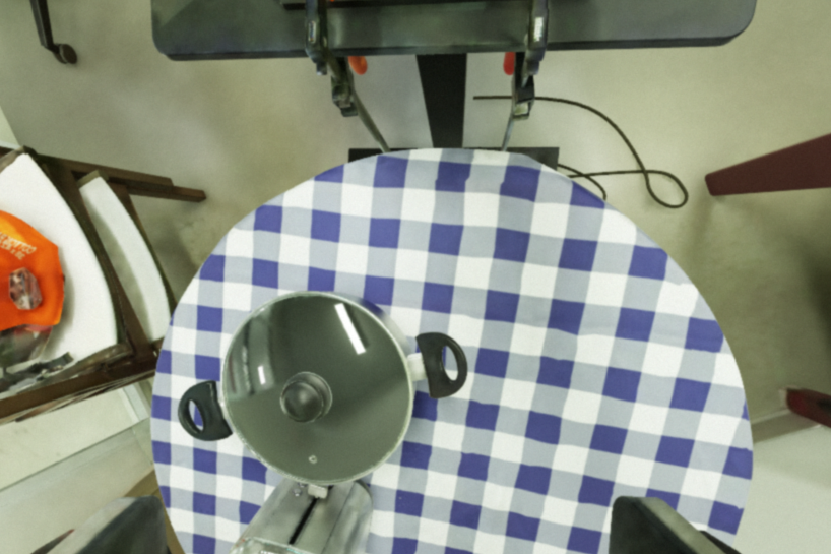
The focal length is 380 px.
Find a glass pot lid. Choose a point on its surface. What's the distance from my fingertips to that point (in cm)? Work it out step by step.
Where the fingertips would meet: pixel (388, 501), depth ≈ 8.7 cm
Glass pot lid: pixel (285, 397), depth ≈ 43.2 cm
Forward = object depth - fingertip depth = 43.2 - 8.7 = 34.5 cm
Right of the fingertips ≈ -12.0 cm
Down from the fingertips ≈ 3.7 cm
Total distance = √(forward² + right² + down²) = √(34.5² + (-12.0)² + 3.7²) = 36.7 cm
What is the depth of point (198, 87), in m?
1.298
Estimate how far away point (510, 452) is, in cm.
56.0
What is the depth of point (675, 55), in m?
1.079
